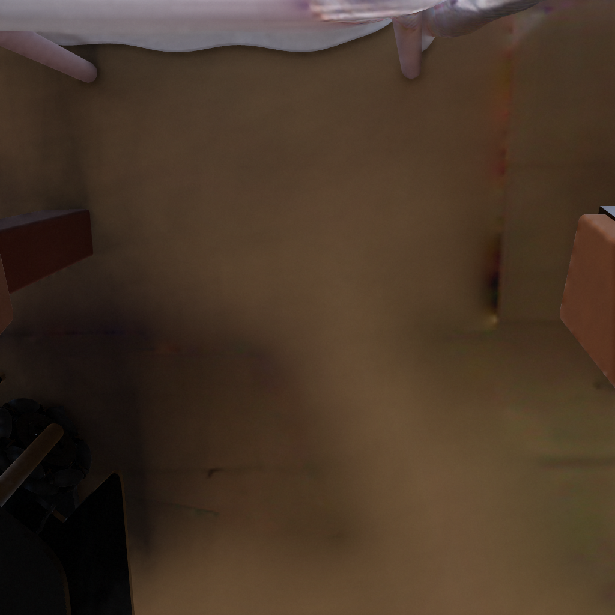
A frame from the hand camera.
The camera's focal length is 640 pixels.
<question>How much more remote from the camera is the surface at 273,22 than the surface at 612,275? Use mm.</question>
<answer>approximately 326 mm</answer>
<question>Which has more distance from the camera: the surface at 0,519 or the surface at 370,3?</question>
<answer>the surface at 0,519</answer>
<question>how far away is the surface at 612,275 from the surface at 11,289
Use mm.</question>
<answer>approximately 599 mm</answer>
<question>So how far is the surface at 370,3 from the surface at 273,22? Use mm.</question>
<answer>approximately 66 mm</answer>
